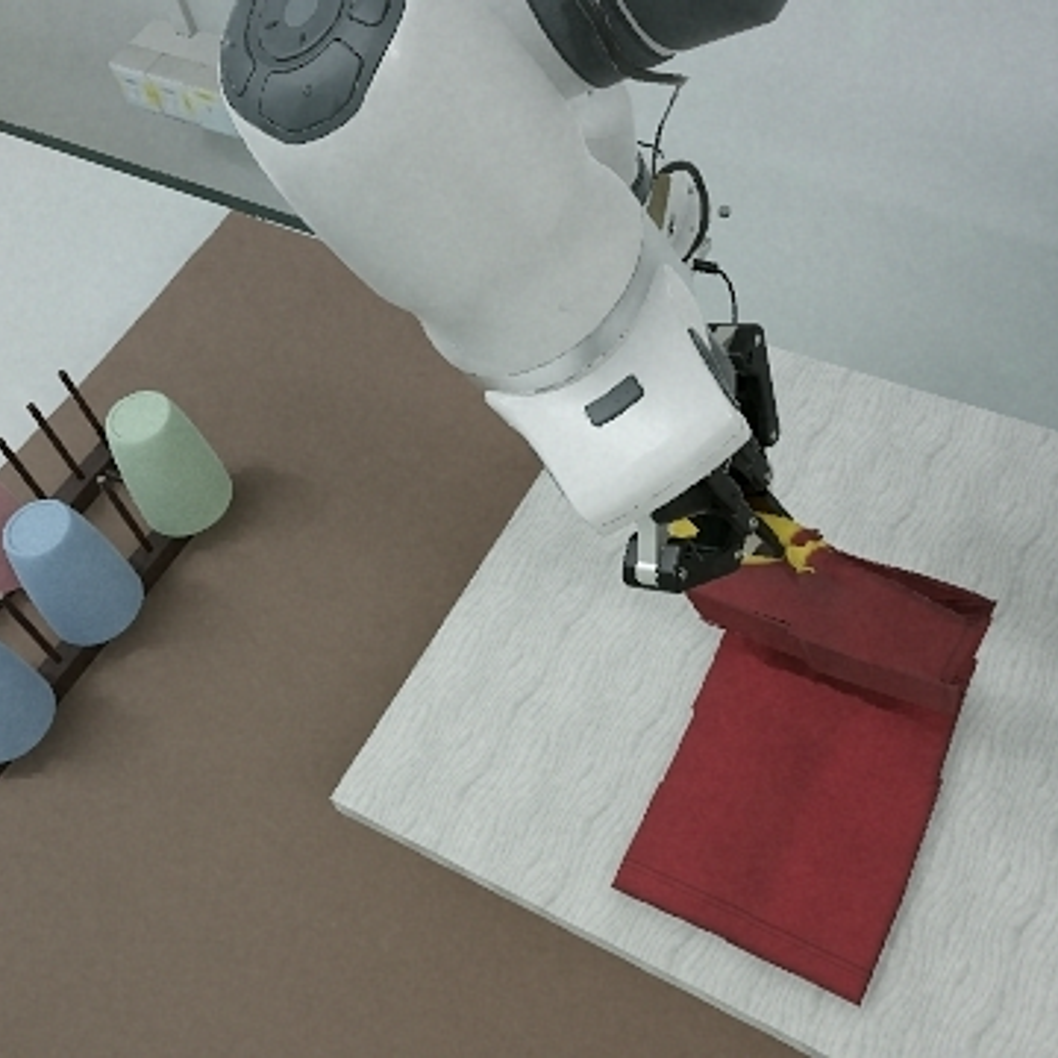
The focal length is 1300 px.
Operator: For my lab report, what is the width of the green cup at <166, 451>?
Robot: 7.2 cm
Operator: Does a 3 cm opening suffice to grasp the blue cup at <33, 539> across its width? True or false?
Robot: false
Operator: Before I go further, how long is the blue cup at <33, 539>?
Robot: 12.2 cm
